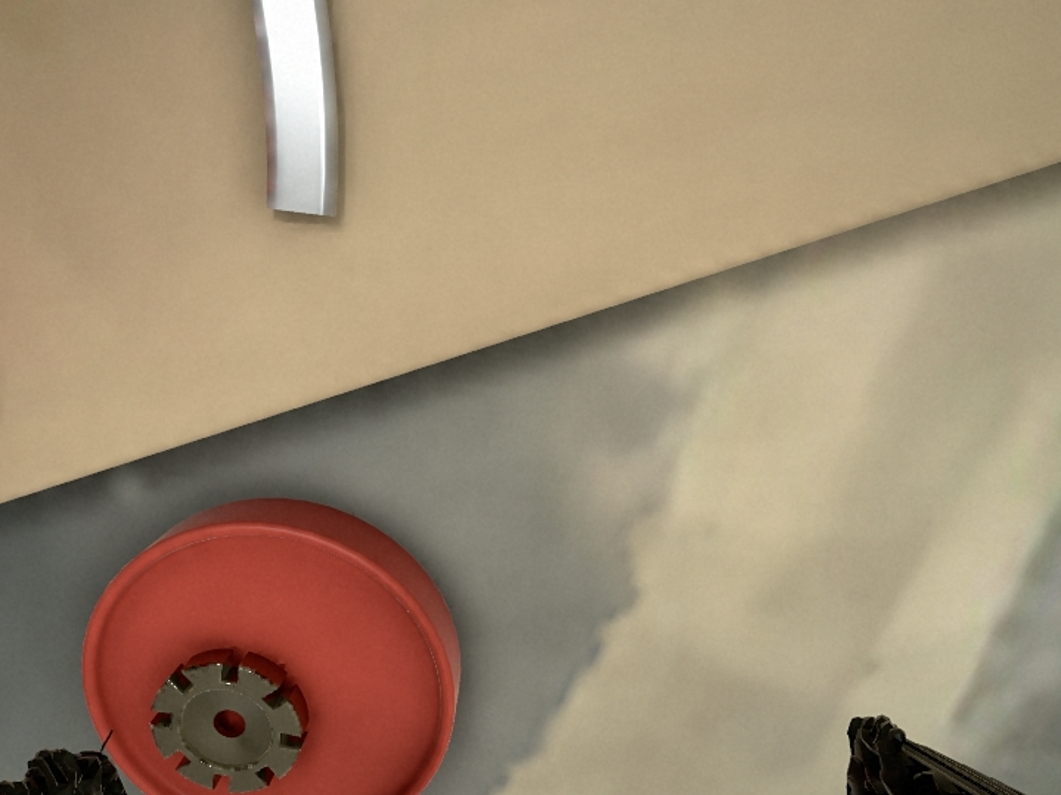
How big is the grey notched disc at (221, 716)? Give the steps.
Real size ~ 3.7 cm
Opposite edges: (160, 685), (299, 755)
Size in pixels = sqrt((299 - 160)**2 + (755 - 685)**2) = 156 px
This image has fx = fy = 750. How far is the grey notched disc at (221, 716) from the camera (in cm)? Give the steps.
Depth = focal length * real size / size in pixels = 750 * 3.7 / 156 = 17.8 cm
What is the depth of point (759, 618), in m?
0.195
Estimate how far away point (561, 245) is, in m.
0.145
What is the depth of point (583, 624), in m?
0.197
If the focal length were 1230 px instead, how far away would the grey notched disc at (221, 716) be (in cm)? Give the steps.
Depth = focal length * real size / size in pixels = 1230 * 3.7 / 156 = 29.2 cm
